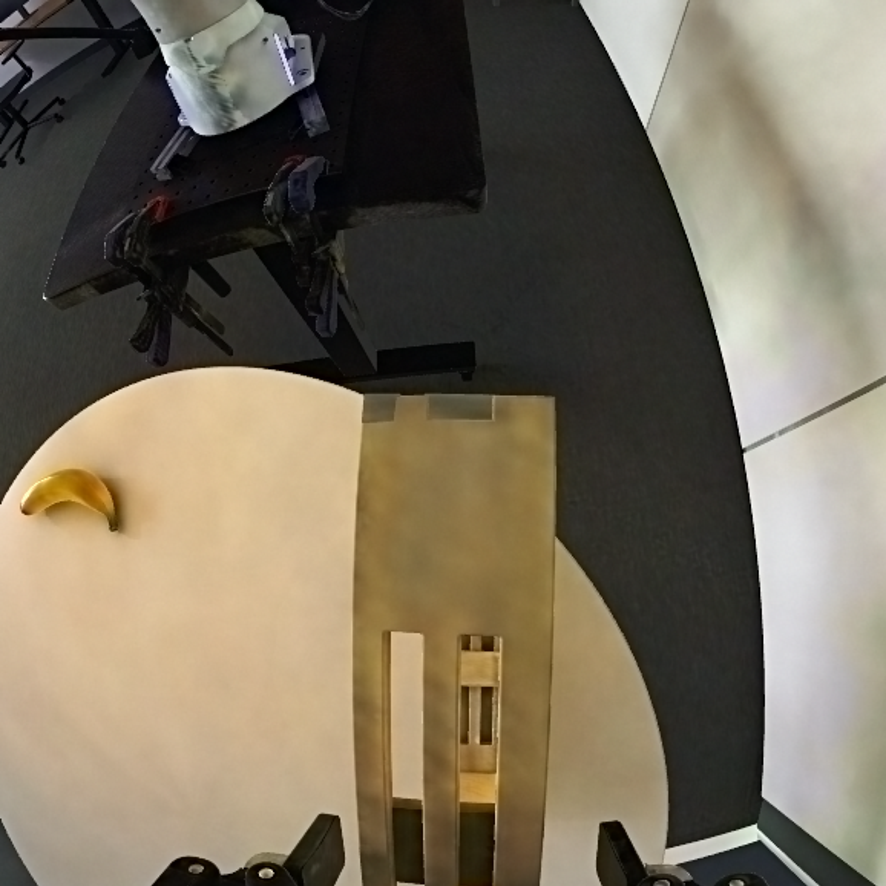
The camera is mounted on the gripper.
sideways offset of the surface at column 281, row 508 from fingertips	left: 0.190 metres
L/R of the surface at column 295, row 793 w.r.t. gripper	left
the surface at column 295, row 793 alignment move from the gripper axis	left: 0.185 metres / down: 0.140 metres
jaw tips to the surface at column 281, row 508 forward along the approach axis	0.267 metres
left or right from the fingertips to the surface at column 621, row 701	right
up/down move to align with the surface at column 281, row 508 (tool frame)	up: 0.145 metres
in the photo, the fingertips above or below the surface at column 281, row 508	below
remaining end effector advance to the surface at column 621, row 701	0.266 metres
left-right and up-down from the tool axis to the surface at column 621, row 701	right: 0.126 metres / down: 0.032 metres
